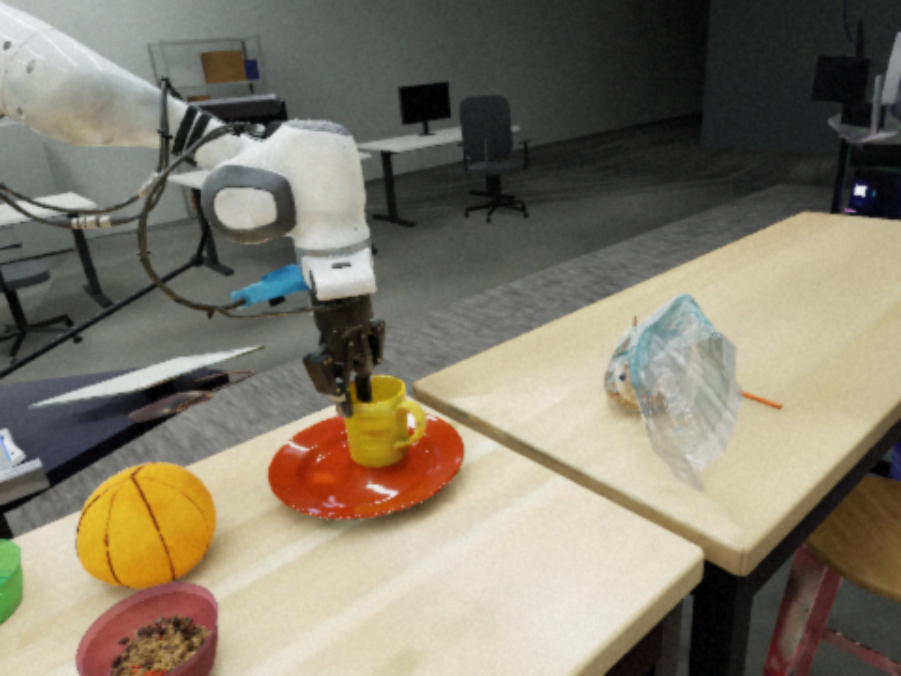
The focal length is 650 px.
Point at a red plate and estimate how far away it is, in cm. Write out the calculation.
Pixel: (321, 485)
Edges: (268, 469), (461, 465)
Span in pixels = √((461 - 268)² + (469 - 465)²) = 193 px
Physical span ≈ 25.4 cm
Distance from the camera = focal length · physical span / span in pixels = 650 · 25.4 / 193 = 85.5 cm
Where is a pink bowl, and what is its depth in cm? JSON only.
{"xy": [119, 626], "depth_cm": 61.5}
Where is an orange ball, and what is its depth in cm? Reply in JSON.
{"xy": [166, 541], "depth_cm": 67.2}
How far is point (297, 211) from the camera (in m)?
0.705
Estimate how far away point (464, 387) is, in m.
1.086
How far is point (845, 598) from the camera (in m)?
1.799
